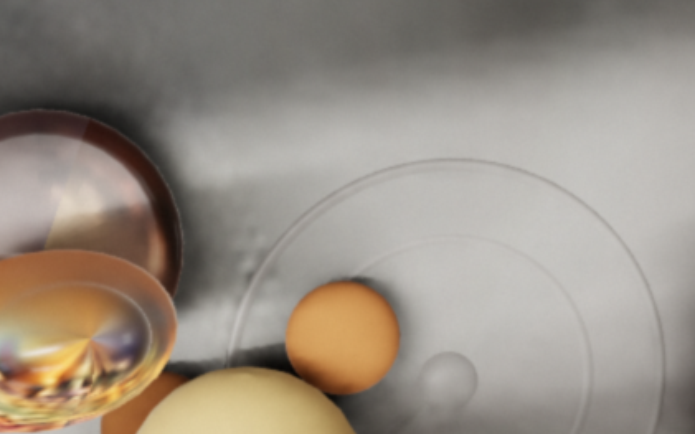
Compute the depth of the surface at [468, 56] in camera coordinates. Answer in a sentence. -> The surface at [468, 56] lies at roughly 199 millimeters from the camera.
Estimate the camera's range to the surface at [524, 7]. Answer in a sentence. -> The range from the camera to the surface at [524, 7] is 199 millimeters.
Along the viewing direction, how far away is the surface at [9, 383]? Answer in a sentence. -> From the viewpoint of this photo, the surface at [9, 383] is 131 millimeters away.
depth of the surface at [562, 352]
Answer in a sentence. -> Looking through the camera, the surface at [562, 352] is about 206 millimeters away.
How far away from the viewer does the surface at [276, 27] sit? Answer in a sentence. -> The surface at [276, 27] lies at roughly 196 millimeters from the camera.
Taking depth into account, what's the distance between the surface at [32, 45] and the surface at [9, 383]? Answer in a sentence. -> The distance separating the surface at [32, 45] and the surface at [9, 383] is roughly 73 millimeters.
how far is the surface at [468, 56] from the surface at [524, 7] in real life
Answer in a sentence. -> The surface at [524, 7] and the surface at [468, 56] are 10 millimeters apart.
